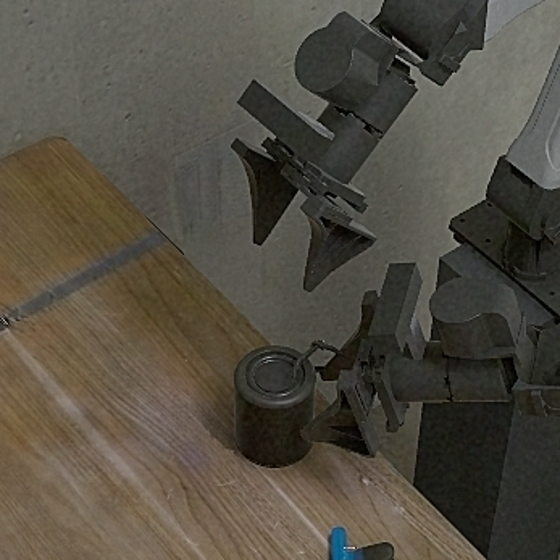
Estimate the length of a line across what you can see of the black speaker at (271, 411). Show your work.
Physical size ~ 12.5 cm
Edges: (253, 462), (295, 348)
Apparent size = sqrt((295 - 253)**2 + (462 - 348)**2) = 121 px
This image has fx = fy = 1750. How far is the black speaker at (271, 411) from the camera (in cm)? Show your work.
Distance from the camera = focal length * physical size / apparent size = 1750 * 12.5 / 121 = 180.8 cm
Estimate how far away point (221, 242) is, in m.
2.402
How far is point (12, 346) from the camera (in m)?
1.884
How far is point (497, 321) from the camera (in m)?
1.517
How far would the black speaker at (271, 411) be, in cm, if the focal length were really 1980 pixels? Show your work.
Distance from the camera = focal length * physical size / apparent size = 1980 * 12.5 / 121 = 204.5 cm
